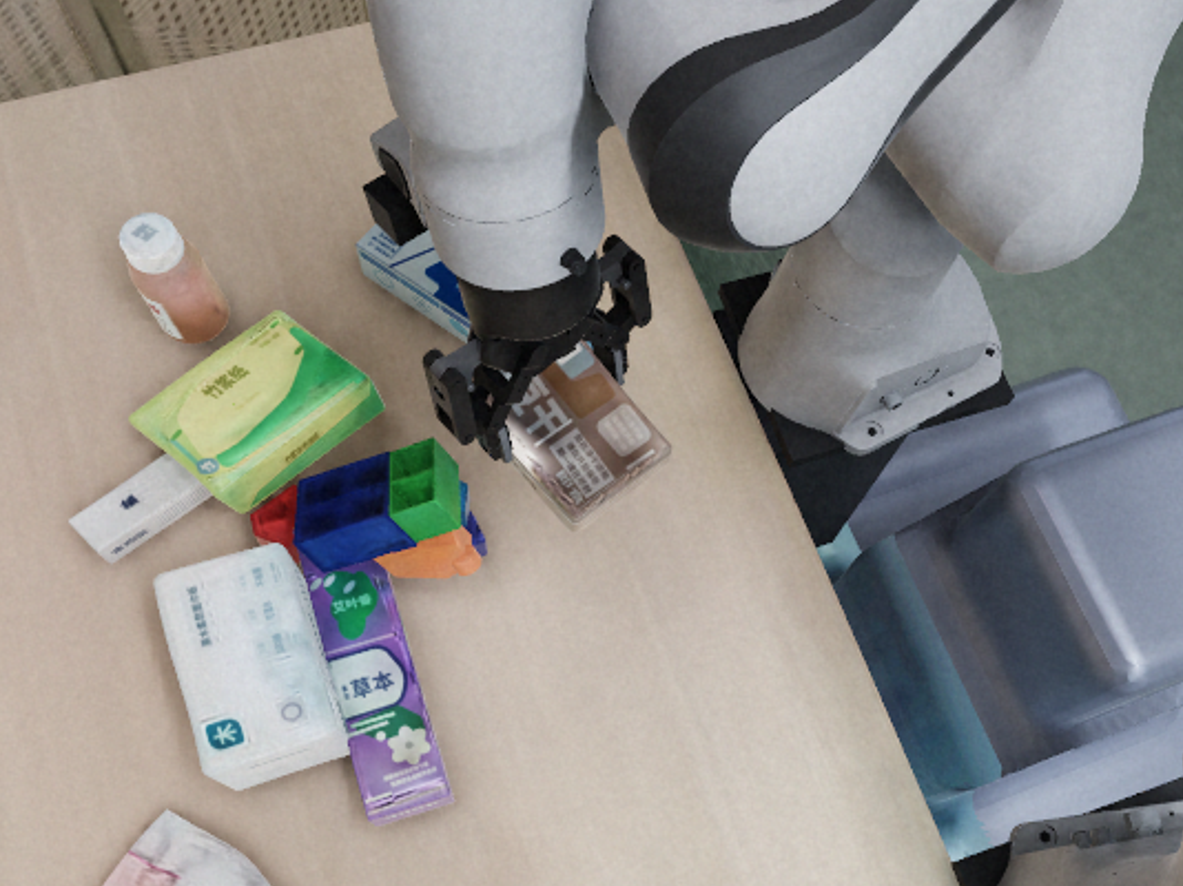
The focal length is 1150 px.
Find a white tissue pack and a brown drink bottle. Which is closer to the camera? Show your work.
White tissue pack: pixel (211, 627), depth ≈ 77.4 cm
Brown drink bottle: pixel (191, 291), depth ≈ 85.9 cm
Depths: 77.4 < 85.9
Answer: white tissue pack
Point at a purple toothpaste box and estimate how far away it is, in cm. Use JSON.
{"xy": [371, 694], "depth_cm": 80.7}
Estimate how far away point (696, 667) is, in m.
0.88
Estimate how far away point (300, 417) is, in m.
0.83
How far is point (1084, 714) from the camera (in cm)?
96.7
